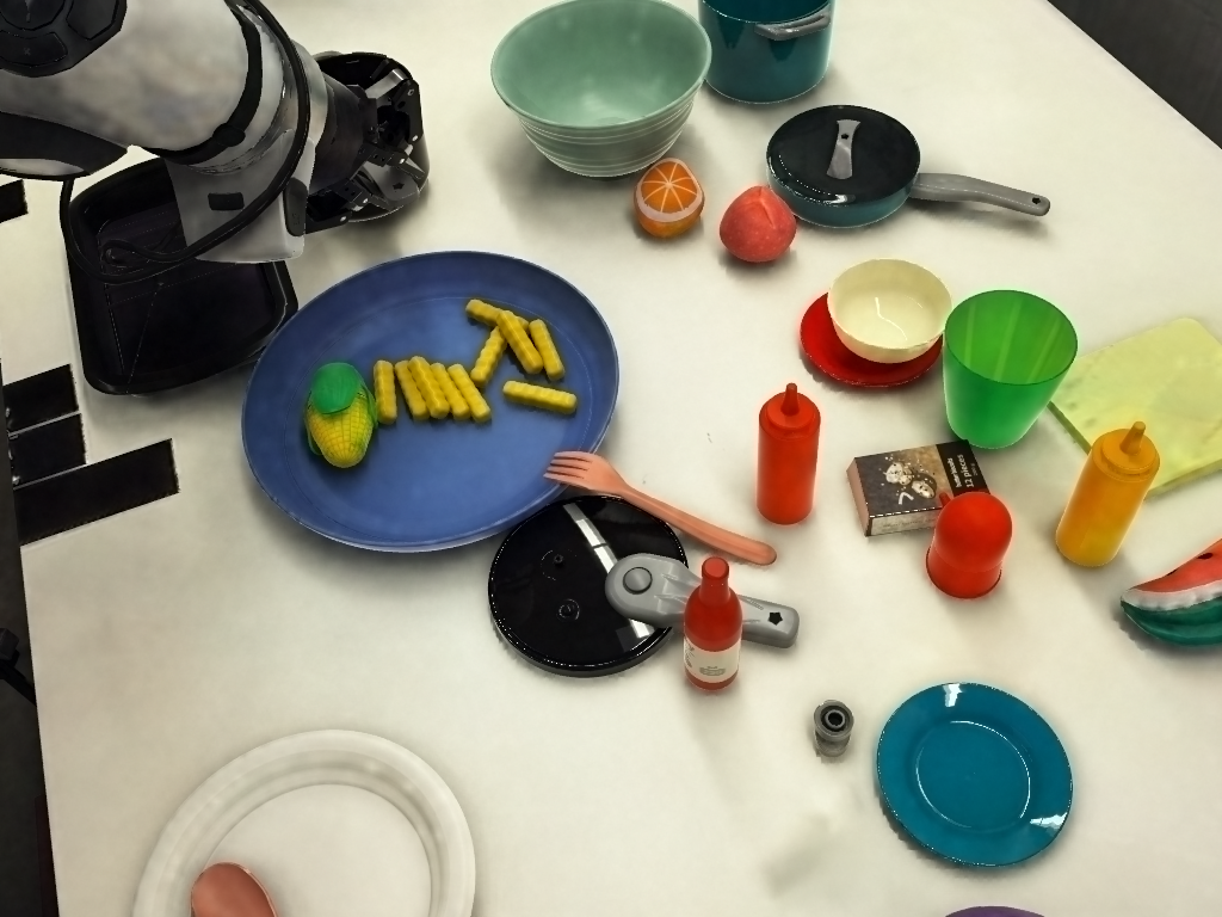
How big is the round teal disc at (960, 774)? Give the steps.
True size: about 9.9 cm
Edge pixels: (877, 774), (1071, 774)
Apparent size = 1071 - 877 = 194 px
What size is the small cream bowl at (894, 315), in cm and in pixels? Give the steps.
True size: about 7.9 cm
Edge pixels: (831, 285), (941, 333)
Apparent size = sqrt((941 - 831)^2 + (333 - 285)^2) = 120 px
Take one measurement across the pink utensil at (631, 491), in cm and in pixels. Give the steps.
True size: about 14.6 cm
Edge pixels: (553, 459), (775, 551)
Apparent size = sqrt((775 - 553)^2 + (551 - 459)^2) = 240 px
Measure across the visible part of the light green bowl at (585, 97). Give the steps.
True size: about 16.2 cm
Edge pixels: (508, 31), (687, 121)
Apparent size = sqrt((687 - 508)^2 + (121 - 31)^2) = 200 px
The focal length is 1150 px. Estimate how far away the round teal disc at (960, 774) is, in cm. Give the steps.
Depth = focal length * true size / apparent size = 1150 * 9.9 / 194 = 58.7 cm
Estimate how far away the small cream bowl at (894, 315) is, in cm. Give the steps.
Depth = focal length * true size / apparent size = 1150 * 7.9 / 120 = 75.7 cm
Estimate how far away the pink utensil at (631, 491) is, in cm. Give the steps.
Depth = focal length * true size / apparent size = 1150 * 14.6 / 240 = 70.0 cm
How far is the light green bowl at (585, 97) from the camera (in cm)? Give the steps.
Depth = focal length * true size / apparent size = 1150 * 16.2 / 200 = 93.2 cm
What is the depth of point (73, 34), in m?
0.483
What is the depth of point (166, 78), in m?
0.518
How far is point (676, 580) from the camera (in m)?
0.674
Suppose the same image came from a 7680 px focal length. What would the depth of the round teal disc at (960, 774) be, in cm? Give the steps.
Depth = focal length * true size / apparent size = 7680 * 9.9 / 194 = 391.9 cm
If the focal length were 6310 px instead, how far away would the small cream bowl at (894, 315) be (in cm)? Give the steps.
Depth = focal length * true size / apparent size = 6310 * 7.9 / 120 = 415.4 cm
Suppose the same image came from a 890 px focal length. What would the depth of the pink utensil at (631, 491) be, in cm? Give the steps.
Depth = focal length * true size / apparent size = 890 * 14.6 / 240 = 54.1 cm
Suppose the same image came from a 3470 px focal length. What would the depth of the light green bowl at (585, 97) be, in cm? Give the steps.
Depth = focal length * true size / apparent size = 3470 * 16.2 / 200 = 281.1 cm
